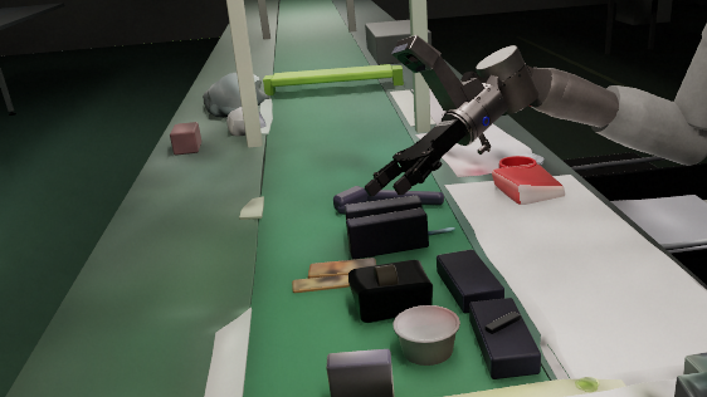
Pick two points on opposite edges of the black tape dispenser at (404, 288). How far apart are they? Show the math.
Physical span ≈ 11.3 cm
Opposite edges: (353, 297), (432, 284)
Span in the image = sqrt((432 - 353)^2 + (297 - 284)^2) = 80 px
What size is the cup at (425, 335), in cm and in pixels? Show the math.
Physical span ≈ 7.2 cm
Opposite edges: (397, 335), (455, 335)
Span in the image = 455 - 397 = 58 px
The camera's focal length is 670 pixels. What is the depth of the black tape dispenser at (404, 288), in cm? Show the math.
Distance = focal length * physical span / span in the image = 670 * 11.3 / 80 = 94.6 cm
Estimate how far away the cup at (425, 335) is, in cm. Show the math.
Distance = focal length * physical span / span in the image = 670 * 7.2 / 58 = 83.2 cm
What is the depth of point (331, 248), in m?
1.182
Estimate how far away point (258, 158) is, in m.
1.657
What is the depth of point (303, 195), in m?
1.422
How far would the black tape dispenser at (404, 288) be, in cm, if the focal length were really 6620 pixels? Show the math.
Distance = focal length * physical span / span in the image = 6620 * 11.3 / 80 = 935.1 cm
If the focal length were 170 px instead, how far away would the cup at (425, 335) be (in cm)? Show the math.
Distance = focal length * physical span / span in the image = 170 * 7.2 / 58 = 21.1 cm
